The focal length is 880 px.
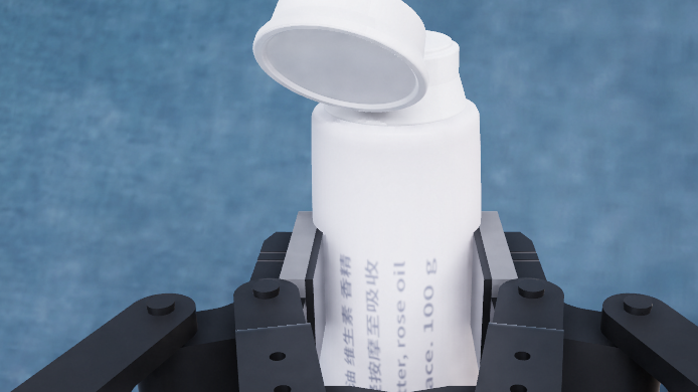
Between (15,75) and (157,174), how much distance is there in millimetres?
84

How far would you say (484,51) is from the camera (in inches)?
15.52

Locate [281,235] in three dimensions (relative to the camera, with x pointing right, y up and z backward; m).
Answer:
(-0.015, -0.009, -0.198)

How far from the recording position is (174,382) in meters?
0.16

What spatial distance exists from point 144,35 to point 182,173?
0.227 feet

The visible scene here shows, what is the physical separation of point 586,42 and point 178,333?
0.29 m

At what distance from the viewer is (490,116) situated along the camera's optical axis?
15.24 inches

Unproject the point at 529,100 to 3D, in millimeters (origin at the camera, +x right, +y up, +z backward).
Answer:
(80, 43, -387)

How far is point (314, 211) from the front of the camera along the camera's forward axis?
192 mm

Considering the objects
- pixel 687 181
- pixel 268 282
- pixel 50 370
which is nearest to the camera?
pixel 50 370

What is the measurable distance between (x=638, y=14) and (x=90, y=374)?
324mm

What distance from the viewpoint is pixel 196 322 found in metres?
0.16

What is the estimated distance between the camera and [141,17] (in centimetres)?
41.5

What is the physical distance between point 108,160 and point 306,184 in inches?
3.57

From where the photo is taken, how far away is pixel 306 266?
0.571ft

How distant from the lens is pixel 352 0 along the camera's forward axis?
0.14 metres

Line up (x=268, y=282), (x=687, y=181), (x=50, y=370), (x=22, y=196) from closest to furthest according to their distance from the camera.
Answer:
(x=50, y=370) < (x=268, y=282) < (x=687, y=181) < (x=22, y=196)

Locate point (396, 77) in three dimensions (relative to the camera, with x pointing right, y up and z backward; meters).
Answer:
(0.008, 0.021, -0.153)

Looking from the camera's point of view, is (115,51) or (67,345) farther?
(115,51)

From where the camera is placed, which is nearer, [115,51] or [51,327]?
[51,327]

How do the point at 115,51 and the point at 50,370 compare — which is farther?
the point at 115,51

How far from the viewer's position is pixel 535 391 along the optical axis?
122 millimetres
